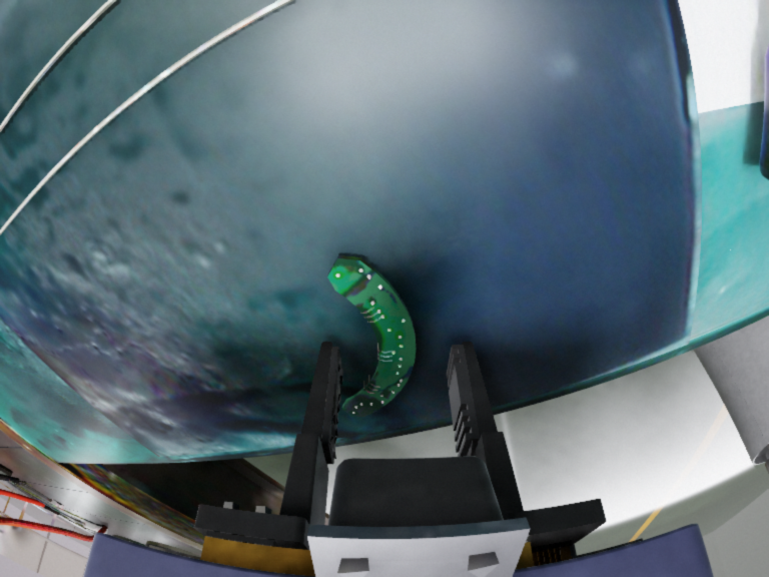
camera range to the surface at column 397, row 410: 165 millimetres
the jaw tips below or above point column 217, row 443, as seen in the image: above
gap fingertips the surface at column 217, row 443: 129 millimetres
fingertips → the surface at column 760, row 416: 424 millimetres
